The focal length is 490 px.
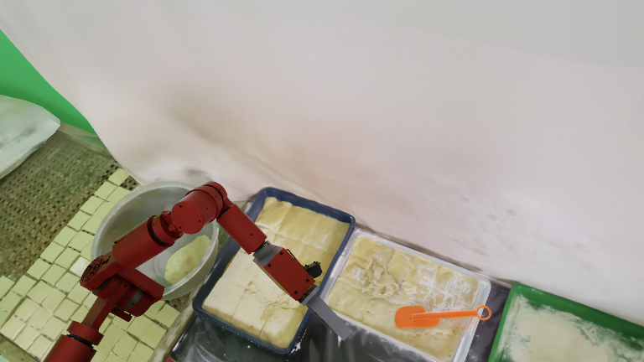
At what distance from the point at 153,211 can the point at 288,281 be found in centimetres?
58.3

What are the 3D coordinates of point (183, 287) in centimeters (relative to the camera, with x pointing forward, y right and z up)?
(103.5, -29.6, -22.6)

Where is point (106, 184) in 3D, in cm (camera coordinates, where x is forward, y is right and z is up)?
(134.0, -59.3, -1.0)

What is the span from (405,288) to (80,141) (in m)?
1.065

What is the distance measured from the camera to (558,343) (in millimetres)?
903

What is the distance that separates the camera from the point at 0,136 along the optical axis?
1.427m

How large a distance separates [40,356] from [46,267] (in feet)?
0.751

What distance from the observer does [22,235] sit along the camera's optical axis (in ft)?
4.274

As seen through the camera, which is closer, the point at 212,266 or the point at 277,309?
the point at 277,309

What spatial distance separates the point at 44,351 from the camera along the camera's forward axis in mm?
1099

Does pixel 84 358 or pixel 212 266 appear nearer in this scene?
pixel 84 358

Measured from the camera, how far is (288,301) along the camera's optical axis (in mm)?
1042

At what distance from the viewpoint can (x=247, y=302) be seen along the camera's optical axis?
41.75 inches

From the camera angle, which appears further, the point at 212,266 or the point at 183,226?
the point at 212,266

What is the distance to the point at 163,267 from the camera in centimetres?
115.8

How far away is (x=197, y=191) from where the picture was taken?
2.481 ft

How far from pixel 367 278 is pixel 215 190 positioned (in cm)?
40.3
